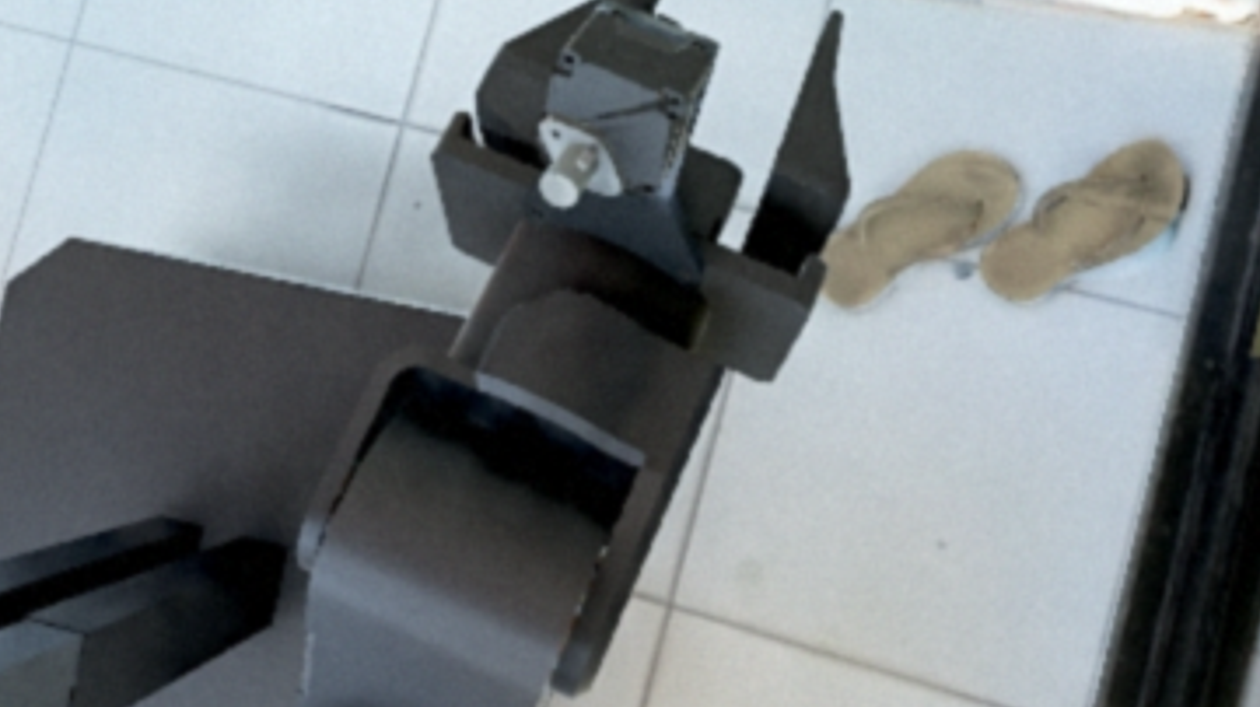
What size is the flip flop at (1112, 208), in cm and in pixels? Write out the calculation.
Real size ≈ 25.5 cm
Endpoints: (984, 283), (1182, 168)
Apparent size = √((1182 − 984)² + (283 − 168)²) = 229 px
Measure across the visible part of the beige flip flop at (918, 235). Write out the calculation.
Real size ≈ 8.4 cm
Endpoints: (892, 196), (934, 258)
Apparent size = √((934 − 892)² + (258 − 196)²) = 75 px
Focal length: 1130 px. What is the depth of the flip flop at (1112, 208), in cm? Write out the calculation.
Distance from the camera = focal length × real size / apparent size = 1130 × 25.5 / 229 = 125.8 cm
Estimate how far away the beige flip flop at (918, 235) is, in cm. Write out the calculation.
Distance from the camera = focal length × real size / apparent size = 1130 × 8.4 / 75 = 126.6 cm
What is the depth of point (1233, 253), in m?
1.265
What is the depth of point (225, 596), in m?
1.016
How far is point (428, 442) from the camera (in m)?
0.259
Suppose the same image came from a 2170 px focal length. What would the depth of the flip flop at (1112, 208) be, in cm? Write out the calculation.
Distance from the camera = focal length × real size / apparent size = 2170 × 25.5 / 229 = 241.6 cm
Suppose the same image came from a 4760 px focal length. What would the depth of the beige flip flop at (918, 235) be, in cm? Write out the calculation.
Distance from the camera = focal length × real size / apparent size = 4760 × 8.4 / 75 = 533.1 cm
